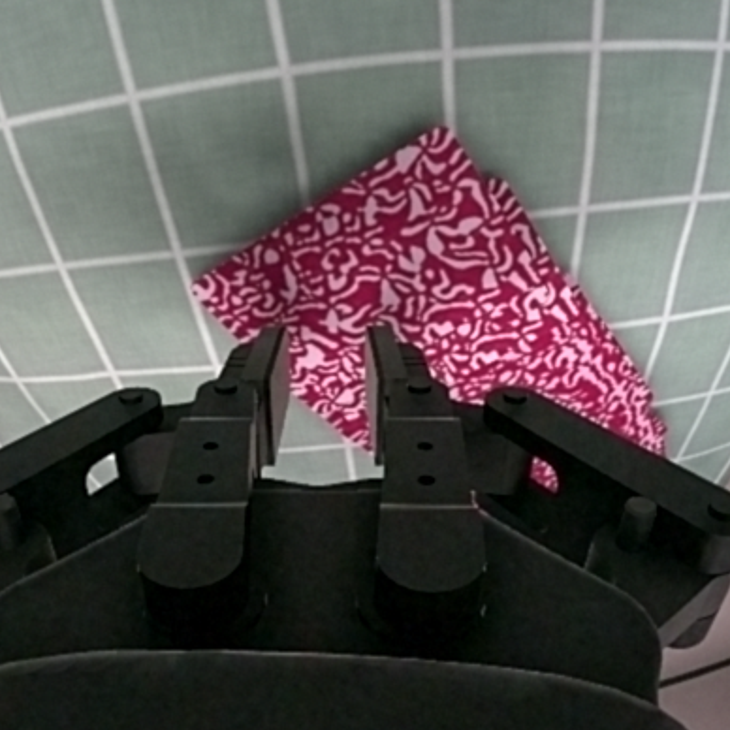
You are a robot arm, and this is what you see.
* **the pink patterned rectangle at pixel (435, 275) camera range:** 16 centimeters
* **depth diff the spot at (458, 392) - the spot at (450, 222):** 5 centimeters
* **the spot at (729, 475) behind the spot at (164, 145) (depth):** 14 centimeters
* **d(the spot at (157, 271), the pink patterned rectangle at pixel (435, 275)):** 8 centimeters
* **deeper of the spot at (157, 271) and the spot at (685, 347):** The spot at (685, 347)
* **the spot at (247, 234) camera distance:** 16 centimeters
